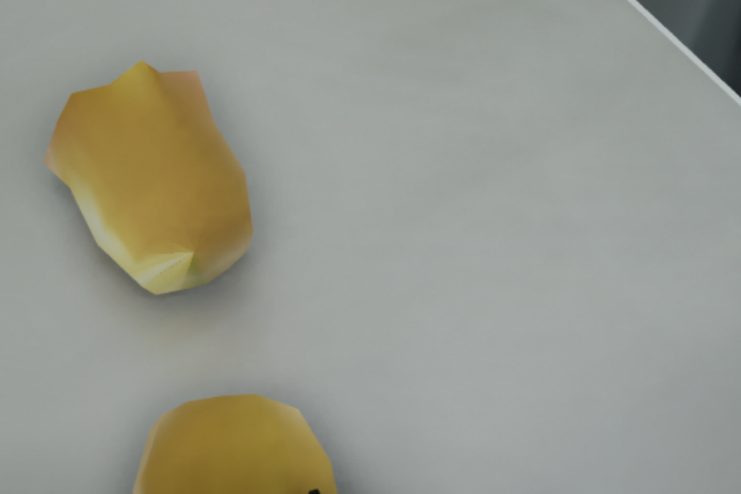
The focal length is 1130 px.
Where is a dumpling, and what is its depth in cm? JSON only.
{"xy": [153, 141], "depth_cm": 18.5}
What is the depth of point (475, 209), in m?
0.207
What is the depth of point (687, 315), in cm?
19.4
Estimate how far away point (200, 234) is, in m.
0.185
